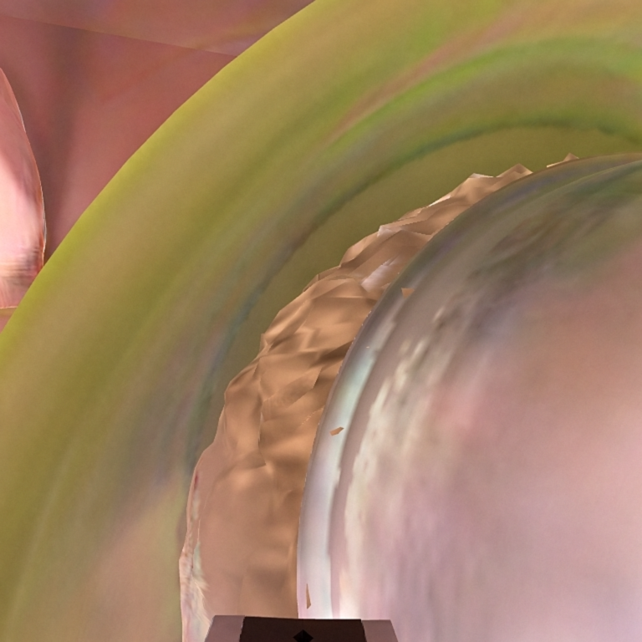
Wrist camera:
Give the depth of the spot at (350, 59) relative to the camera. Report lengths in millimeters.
81 mm.
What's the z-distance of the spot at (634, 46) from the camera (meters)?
0.121 m.
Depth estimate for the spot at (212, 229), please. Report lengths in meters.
0.080 m.
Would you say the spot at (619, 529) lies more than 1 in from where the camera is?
Yes.
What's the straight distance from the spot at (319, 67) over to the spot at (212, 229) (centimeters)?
3.3 cm.
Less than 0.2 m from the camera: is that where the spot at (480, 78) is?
Yes.
